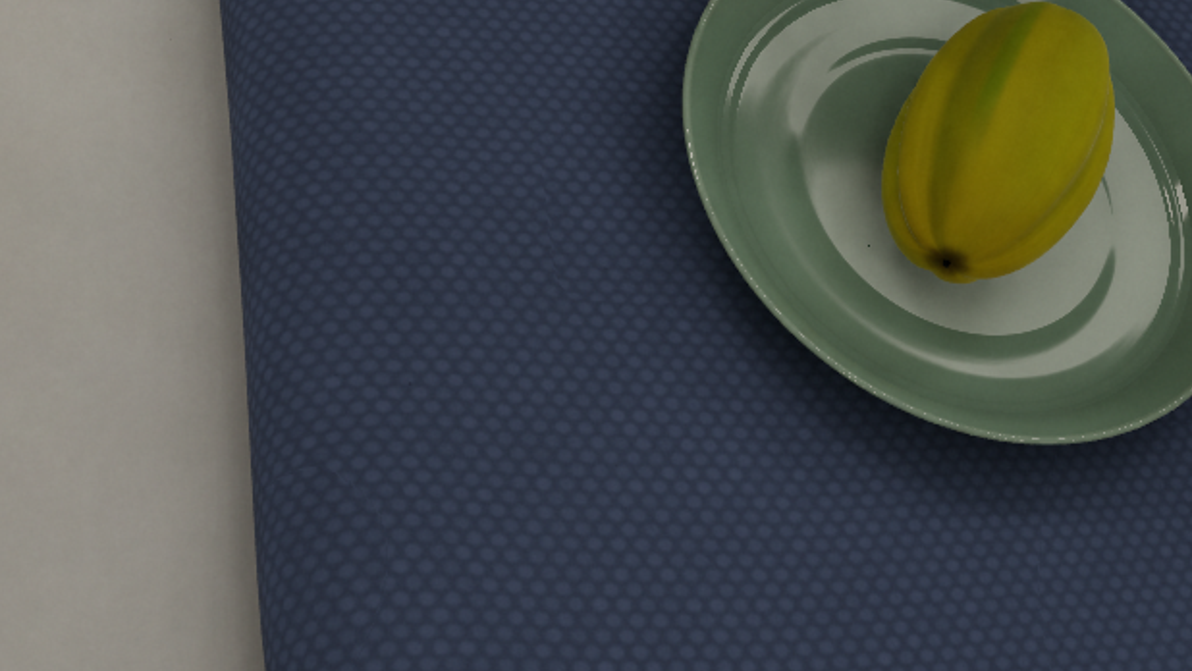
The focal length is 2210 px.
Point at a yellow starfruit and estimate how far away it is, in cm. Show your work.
Position in the image: (1042, 135)
Opposite edges: (936, 275), (1068, 9)
Span in pixels = √((1068 - 936)² + (275 - 9)²) = 297 px
True span ≈ 9.6 cm
Distance = focal length × true span / span in pixels = 2210 × 9.6 / 297 = 71.4 cm
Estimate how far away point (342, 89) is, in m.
0.656
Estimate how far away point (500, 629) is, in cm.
58.1
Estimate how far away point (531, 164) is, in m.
0.666
